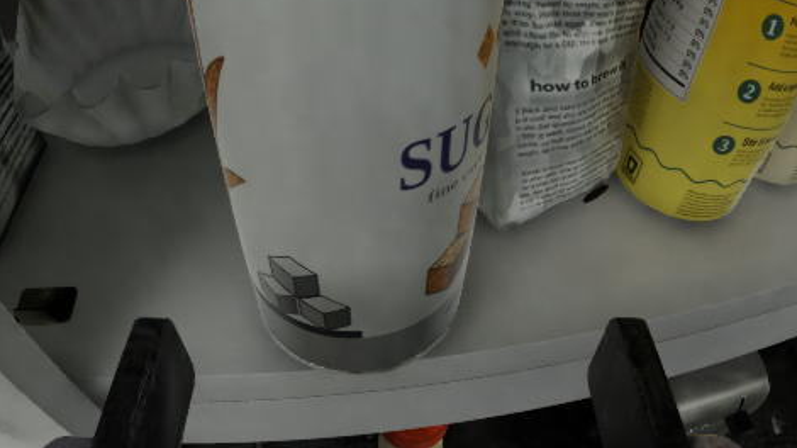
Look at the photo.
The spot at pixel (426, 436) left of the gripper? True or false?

false

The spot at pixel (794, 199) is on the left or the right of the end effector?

Going by the photo, right.

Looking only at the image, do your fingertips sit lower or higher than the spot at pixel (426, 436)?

The fingertips are higher in the image.

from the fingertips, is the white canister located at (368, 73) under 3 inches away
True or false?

true

